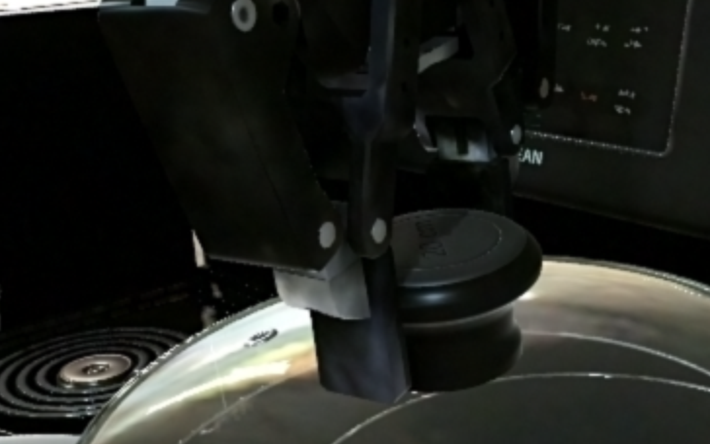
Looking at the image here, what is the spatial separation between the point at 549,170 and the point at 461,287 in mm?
338

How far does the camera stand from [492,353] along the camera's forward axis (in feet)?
0.832

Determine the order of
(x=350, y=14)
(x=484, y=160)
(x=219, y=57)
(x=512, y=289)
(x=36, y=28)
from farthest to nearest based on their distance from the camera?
(x=36, y=28), (x=484, y=160), (x=512, y=289), (x=350, y=14), (x=219, y=57)

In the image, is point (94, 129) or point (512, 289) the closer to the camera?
point (512, 289)

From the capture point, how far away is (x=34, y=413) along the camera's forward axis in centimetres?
66.6

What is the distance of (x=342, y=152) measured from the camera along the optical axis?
8.97 inches

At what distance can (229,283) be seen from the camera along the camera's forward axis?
0.890 meters

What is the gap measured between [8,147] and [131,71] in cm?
70.8

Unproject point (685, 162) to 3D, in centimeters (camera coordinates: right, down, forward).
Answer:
(15.7, -2.9, 49.5)

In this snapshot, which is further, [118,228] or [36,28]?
[118,228]

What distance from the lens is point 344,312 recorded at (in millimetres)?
227

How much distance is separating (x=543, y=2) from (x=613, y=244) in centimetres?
37.5

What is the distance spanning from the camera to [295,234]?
0.201 m

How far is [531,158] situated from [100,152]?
457mm

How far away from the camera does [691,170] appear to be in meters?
0.492

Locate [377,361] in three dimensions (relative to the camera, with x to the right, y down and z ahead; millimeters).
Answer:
(5, 32, 240)

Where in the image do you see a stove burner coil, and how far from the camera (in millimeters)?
(78, 380), 712 millimeters

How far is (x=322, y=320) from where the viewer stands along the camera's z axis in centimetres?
24.5
